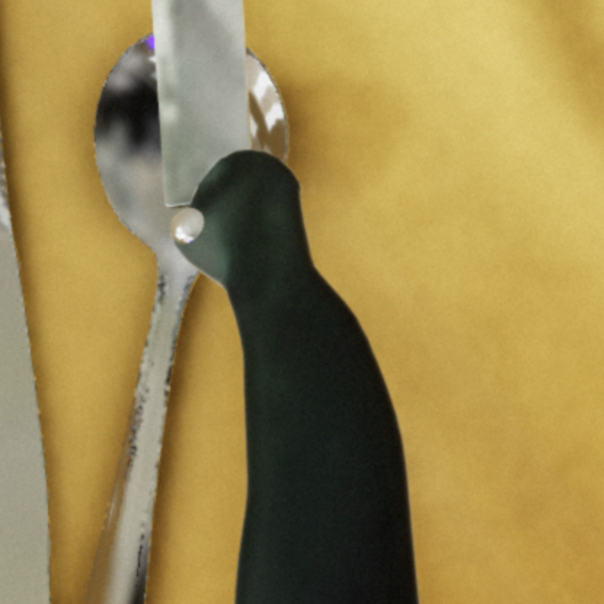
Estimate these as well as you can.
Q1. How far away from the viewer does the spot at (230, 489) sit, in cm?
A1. ~21 centimeters

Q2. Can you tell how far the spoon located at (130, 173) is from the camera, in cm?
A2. ~22 centimeters

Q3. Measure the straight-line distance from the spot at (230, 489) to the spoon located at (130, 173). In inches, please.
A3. ~3 inches

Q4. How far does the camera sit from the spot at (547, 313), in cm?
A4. ~22 centimeters

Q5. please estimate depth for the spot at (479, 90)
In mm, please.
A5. ~231 millimeters

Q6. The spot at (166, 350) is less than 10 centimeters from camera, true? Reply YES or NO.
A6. NO

